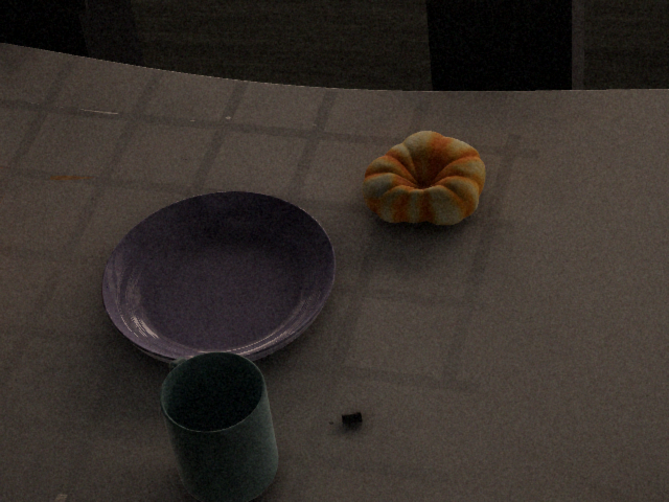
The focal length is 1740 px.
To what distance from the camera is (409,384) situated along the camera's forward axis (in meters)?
1.366

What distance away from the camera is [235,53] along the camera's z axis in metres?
2.792

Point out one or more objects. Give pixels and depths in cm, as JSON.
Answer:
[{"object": "purple plate", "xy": [153, 289], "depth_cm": 146.0}, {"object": "teal mug", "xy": [229, 400], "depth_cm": 131.6}]

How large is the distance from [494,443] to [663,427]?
0.127m

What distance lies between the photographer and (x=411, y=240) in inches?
58.17

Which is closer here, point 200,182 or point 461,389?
point 461,389

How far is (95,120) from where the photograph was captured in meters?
1.627

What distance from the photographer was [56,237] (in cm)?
152.1

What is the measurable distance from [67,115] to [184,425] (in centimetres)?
43.8

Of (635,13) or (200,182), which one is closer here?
(200,182)

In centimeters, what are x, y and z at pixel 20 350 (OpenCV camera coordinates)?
(-25.8, 8.2, 143.1)

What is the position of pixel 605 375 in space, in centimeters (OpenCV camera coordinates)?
(21.1, 9.7, 135.3)

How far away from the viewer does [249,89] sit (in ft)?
5.373

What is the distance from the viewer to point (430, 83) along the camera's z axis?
106.09 inches

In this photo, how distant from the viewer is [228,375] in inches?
51.01

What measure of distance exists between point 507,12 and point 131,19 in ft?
1.563

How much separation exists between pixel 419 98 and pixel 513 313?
282mm

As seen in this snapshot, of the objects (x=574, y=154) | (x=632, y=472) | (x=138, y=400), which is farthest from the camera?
(x=574, y=154)
